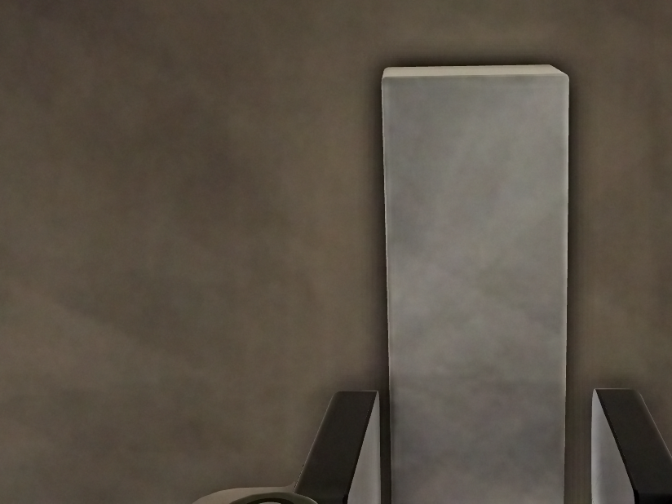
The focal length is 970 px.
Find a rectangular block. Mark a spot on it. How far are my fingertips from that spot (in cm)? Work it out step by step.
Where the fingertips would meet: pixel (487, 454), depth ~ 14.4 cm
Rectangular block: pixel (456, 285), depth ~ 13.8 cm
Forward = object depth - fingertip depth = 13.8 - 14.4 = -0.6 cm
Right of the fingertips ~ -0.5 cm
Down from the fingertips ~ -2.6 cm
Total distance = sqrt(forward**2 + right**2 + down**2) = sqrt((-0.6)**2 + (-0.5)**2 + (-2.6)**2) = 2.7 cm
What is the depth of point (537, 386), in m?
0.141
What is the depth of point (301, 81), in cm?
14.8
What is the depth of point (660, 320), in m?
0.157
